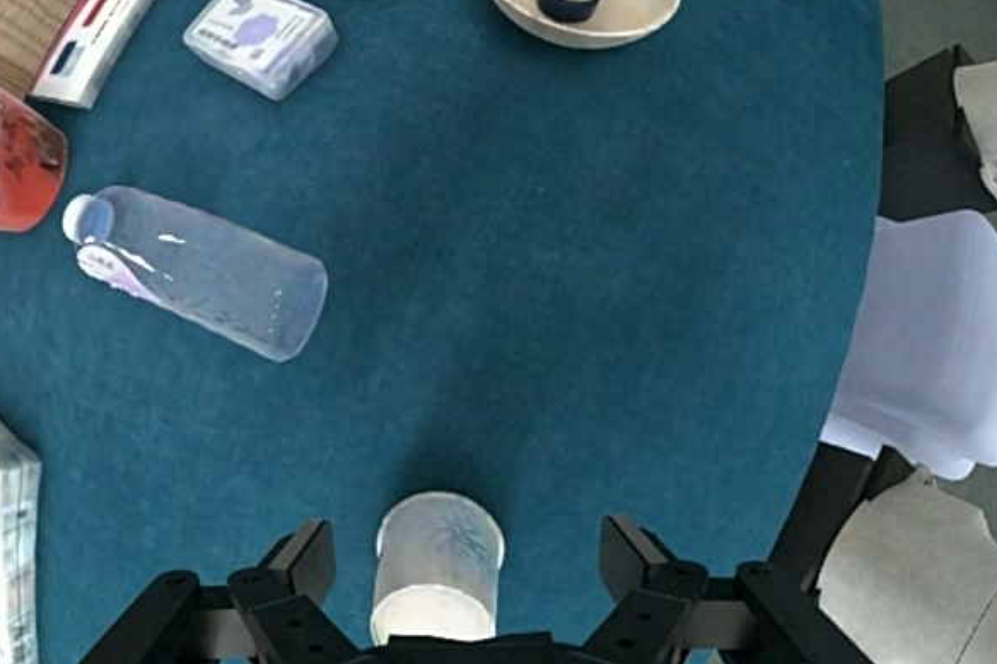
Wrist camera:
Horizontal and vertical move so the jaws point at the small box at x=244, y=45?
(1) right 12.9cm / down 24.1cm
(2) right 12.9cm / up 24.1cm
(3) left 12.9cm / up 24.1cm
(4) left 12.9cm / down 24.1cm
3
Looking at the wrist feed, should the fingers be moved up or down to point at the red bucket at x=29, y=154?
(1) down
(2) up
2
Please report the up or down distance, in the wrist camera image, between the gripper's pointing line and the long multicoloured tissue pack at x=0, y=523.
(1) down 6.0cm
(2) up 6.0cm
1
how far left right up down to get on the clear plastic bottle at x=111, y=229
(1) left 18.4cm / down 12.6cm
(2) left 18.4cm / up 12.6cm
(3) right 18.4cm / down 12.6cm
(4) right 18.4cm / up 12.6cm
2
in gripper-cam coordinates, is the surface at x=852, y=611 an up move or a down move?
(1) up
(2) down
2
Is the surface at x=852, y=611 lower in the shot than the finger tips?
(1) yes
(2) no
1
